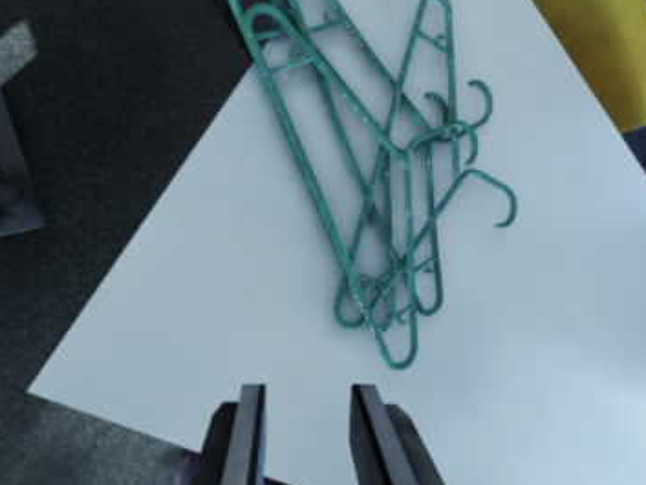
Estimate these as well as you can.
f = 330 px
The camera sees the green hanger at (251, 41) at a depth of 31.0 cm.
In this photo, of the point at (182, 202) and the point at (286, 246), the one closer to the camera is the point at (182, 202).
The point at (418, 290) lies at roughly 44.9 cm from the camera.
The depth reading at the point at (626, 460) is 73.6 cm.
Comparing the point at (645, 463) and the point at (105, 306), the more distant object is the point at (645, 463).
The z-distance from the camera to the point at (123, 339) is 27.9 cm.
